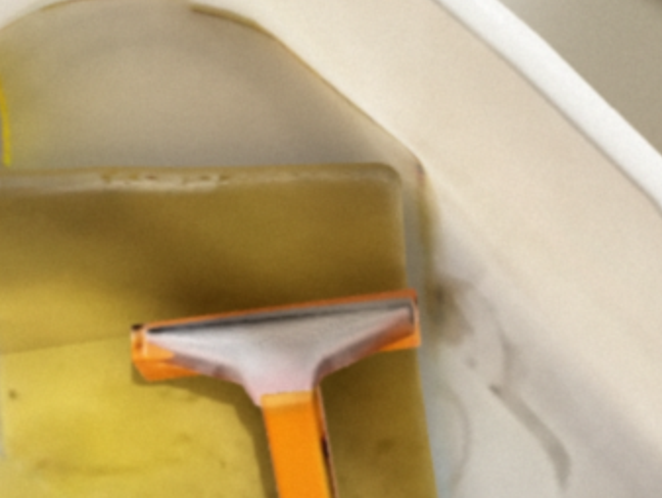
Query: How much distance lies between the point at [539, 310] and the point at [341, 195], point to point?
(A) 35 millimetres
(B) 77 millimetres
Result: A
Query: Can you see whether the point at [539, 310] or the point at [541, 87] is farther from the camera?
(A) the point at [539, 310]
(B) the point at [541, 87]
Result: A
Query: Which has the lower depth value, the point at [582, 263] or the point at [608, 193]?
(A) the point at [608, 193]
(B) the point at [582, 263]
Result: A
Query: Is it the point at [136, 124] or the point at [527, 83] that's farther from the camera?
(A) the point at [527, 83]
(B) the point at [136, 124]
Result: B
